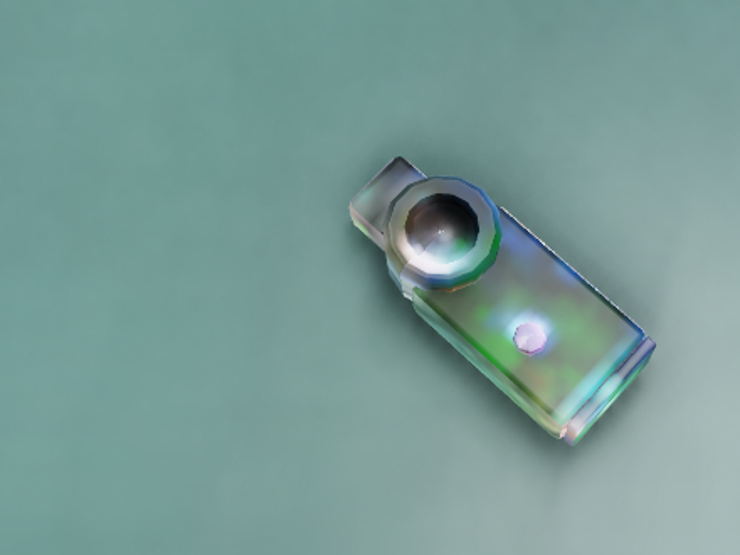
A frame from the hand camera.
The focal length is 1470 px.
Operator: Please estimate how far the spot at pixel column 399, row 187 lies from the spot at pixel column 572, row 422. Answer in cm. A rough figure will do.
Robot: 3
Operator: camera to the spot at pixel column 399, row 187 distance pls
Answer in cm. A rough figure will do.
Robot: 15
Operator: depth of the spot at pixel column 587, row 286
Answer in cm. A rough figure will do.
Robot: 14
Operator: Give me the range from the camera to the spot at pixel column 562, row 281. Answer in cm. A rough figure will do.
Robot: 14
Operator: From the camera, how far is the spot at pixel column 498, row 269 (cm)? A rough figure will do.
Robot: 15
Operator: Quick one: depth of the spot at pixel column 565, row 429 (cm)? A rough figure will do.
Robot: 14
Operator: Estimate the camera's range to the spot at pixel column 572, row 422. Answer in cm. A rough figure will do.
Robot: 14
